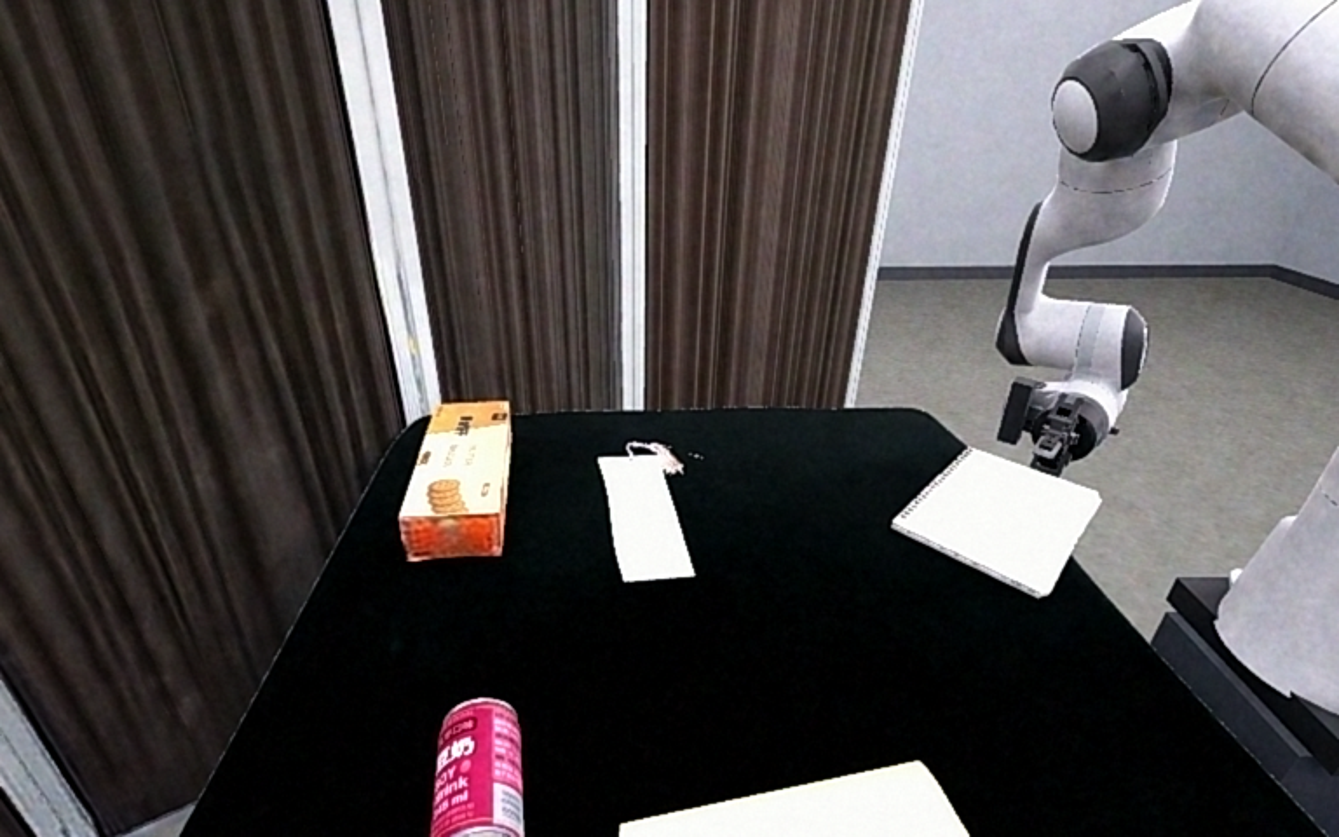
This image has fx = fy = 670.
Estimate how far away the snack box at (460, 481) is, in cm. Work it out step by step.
True span ≈ 9.2 cm
Opposite edges: (411, 477), (507, 485)
Span in pixels = √((507 − 411)² + (485 − 477)²) = 96 px
Depth = focal length × true span ÷ span in pixels = 670 × 9.2 ÷ 96 = 64.2 cm
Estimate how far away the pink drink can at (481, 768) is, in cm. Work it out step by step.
True span ≈ 5.1 cm
Opposite edges: (435, 768), (521, 768)
Span in pixels = 521 − 435 = 86 px
Depth = focal length × true span ÷ span in pixels = 670 × 5.1 ÷ 86 = 39.7 cm
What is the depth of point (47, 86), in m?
0.58
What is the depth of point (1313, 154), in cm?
46.7
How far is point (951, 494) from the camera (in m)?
0.73
